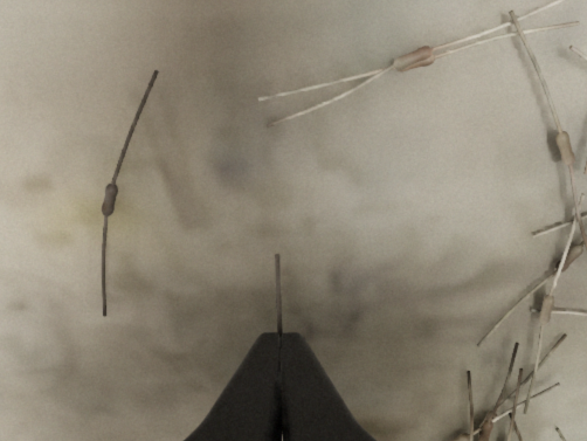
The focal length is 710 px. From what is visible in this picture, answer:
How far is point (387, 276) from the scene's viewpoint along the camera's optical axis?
0.497ft

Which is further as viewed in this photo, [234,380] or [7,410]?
[7,410]

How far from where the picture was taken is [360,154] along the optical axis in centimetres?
13.7

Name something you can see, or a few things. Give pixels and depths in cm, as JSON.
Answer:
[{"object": "resistor", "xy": [484, 434], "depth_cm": 16.6}, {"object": "thin grey wire", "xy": [277, 270], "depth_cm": 10.3}]

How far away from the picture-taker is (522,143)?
13.6 centimetres

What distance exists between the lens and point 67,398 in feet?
0.55

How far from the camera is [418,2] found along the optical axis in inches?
4.85

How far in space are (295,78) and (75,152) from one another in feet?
0.15

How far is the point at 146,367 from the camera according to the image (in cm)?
16.3

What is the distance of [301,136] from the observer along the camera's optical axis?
0.444ft

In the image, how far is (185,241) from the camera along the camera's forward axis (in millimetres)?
147

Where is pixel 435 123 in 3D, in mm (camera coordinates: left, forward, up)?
(-27, 134, 18)

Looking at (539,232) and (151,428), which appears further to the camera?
(151,428)

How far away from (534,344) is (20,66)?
122 mm

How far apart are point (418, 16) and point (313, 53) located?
19 millimetres

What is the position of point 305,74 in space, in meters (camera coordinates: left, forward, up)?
(-0.002, 0.129, 0.027)

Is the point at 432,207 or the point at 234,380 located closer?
the point at 234,380
